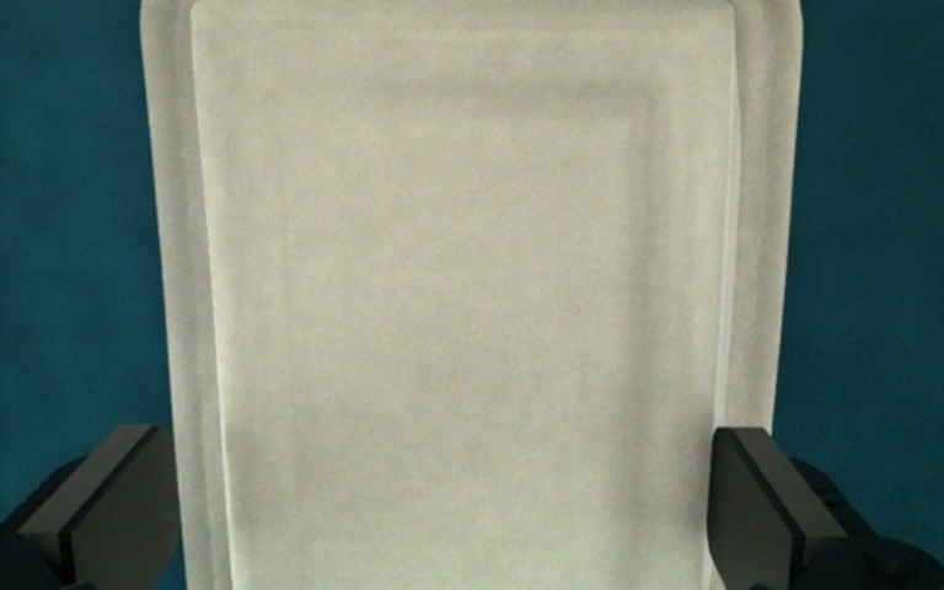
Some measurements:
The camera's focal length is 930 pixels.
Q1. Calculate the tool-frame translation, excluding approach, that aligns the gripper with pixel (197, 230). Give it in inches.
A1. It's 1.9 inches to the left and 1.3 inches up.

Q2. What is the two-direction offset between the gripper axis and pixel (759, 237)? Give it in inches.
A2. To line the gripper up with pixel (759, 237) in its own frame, it should move 2.4 inches to the right and 1.2 inches up.

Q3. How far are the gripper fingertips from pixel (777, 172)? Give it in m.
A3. The gap is 0.088 metres.

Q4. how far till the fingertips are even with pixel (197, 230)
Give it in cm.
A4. Pixel (197, 230): 3.7 centimetres.

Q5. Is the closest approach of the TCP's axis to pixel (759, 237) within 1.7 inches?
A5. No

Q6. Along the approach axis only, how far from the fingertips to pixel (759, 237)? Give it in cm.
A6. Around 4.1 centimetres forward.

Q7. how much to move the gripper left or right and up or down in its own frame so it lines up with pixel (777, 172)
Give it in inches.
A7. The in-plane displacement from the gripper axis to pixel (777, 172) amounts to 2.5 inches to the right and 1.7 inches up.

